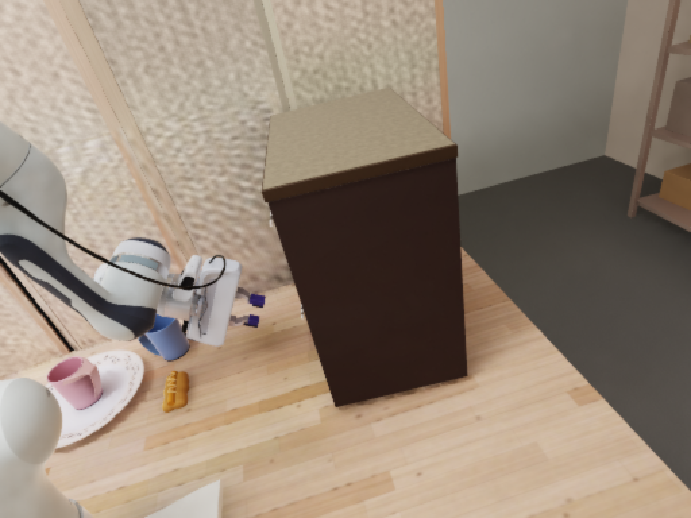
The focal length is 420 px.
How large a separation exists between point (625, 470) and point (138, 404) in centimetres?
93.4

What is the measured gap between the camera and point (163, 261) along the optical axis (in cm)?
74.0

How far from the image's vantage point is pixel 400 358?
753 mm

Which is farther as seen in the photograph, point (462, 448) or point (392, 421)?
point (392, 421)

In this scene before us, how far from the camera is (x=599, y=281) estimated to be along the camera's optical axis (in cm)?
203.0

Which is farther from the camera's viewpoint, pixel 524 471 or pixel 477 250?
pixel 477 250

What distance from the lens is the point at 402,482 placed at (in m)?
0.675

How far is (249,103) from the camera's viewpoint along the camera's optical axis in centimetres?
92.1

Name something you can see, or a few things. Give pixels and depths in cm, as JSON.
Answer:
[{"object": "tall dark brown box", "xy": [383, 203], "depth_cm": 58.5}, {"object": "hot dog toy", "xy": [173, 398], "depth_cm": 89.2}, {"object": "pink mug", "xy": [77, 375], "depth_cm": 89.5}]

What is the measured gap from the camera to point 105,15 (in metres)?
0.791

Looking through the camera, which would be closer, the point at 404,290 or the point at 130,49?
the point at 404,290

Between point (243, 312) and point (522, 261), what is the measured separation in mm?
1694

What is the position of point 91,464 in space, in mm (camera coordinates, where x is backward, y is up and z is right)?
(-822, -406, -502)

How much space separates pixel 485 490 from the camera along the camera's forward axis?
0.640 m

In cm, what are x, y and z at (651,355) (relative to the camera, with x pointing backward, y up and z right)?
(-163.6, -37.9, 120.0)

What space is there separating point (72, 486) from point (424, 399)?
68.8 centimetres

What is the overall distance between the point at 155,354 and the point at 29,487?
0.593 meters

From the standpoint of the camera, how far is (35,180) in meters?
0.539
